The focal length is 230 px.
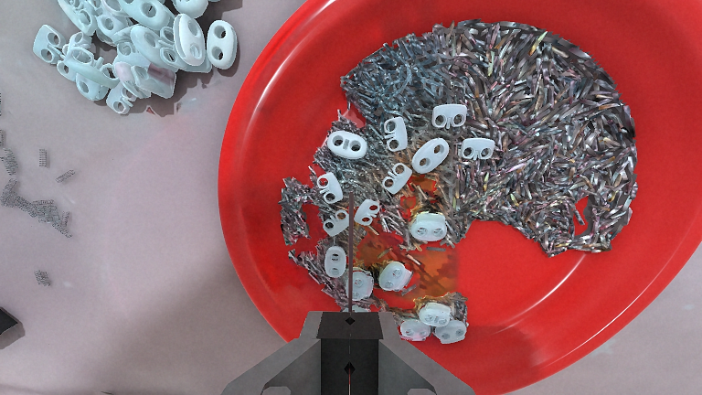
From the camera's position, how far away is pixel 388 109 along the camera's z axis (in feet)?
0.40

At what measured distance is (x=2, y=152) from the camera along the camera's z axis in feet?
0.47

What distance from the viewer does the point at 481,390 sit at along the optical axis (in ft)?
0.52

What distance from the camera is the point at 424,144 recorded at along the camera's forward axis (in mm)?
130

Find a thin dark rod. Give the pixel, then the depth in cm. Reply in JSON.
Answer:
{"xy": [351, 201], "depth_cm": 6.1}

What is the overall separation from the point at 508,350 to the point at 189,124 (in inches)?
10.30

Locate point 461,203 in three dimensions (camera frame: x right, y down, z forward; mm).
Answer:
(70, 4, 144)

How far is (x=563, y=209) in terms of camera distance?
0.472ft

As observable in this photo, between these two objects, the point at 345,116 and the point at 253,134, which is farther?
the point at 345,116

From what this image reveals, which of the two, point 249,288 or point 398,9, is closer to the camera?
point 398,9

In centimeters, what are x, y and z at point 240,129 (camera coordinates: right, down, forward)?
(-5.1, -3.2, 10.7)

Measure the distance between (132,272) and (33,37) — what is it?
14.9cm

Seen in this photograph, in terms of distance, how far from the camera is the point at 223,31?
0.12m

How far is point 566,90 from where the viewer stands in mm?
123

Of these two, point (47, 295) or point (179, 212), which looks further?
point (47, 295)

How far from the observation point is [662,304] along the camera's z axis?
0.17 m

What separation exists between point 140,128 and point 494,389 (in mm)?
286
